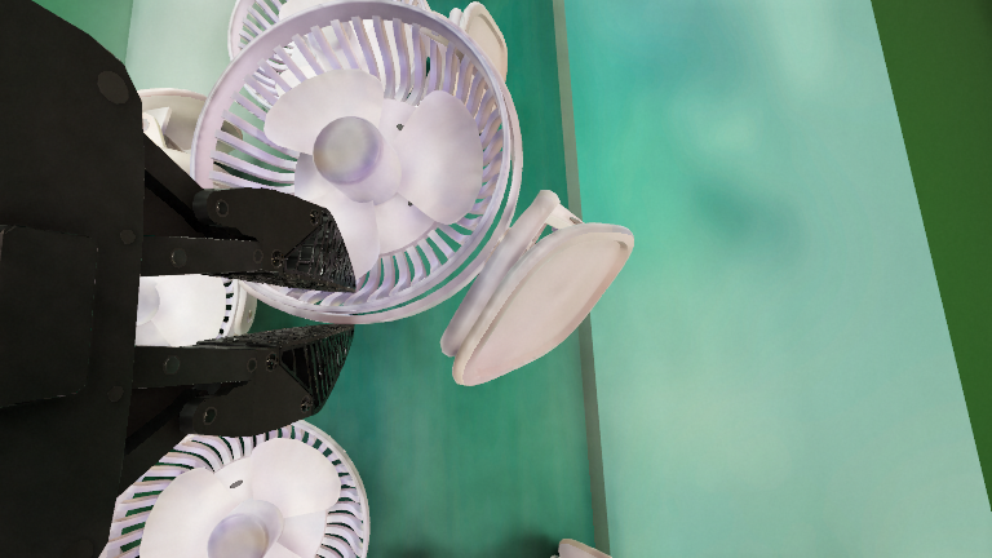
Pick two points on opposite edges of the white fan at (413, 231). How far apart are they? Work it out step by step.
True span ≈ 20.3 cm
Edge pixels: (255, 37), (522, 365)
Span in pixels = √((522 - 255)² + (365 - 37)²) = 423 px
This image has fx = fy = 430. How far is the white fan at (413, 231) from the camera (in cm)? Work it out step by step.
Depth = focal length · true span / span in pixels = 430 · 20.3 / 423 = 20.6 cm
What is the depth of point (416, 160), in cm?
21.8
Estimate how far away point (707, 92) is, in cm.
45.4
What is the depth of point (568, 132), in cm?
41.2
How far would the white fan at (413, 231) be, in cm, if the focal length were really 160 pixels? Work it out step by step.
Depth = focal length · true span / span in pixels = 160 · 20.3 / 423 = 7.7 cm
